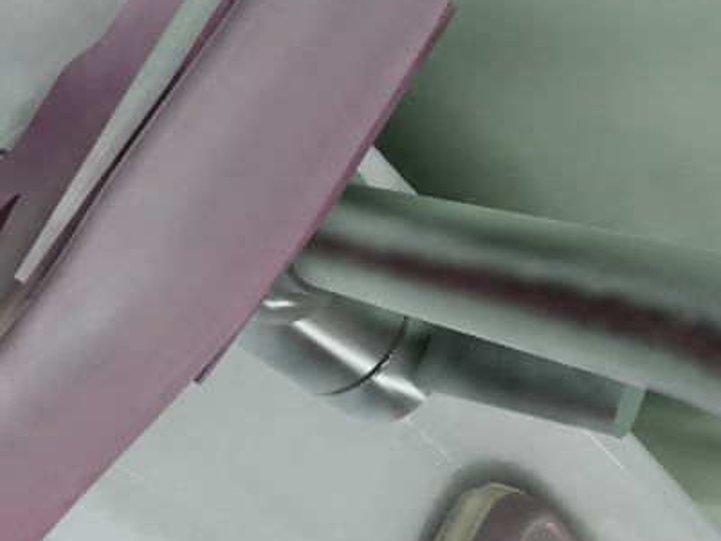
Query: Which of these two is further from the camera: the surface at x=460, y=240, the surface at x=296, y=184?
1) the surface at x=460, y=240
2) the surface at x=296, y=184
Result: 1)
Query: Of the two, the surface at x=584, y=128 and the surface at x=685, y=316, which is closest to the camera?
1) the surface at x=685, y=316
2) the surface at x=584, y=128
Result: 1)
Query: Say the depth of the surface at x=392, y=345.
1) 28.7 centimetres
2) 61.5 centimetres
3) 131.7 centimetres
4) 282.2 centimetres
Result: 1)
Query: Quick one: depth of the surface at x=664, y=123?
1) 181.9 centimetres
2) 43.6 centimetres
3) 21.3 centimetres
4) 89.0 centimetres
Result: 2)
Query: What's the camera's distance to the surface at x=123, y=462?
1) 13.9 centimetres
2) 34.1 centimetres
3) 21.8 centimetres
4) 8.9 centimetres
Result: 2)
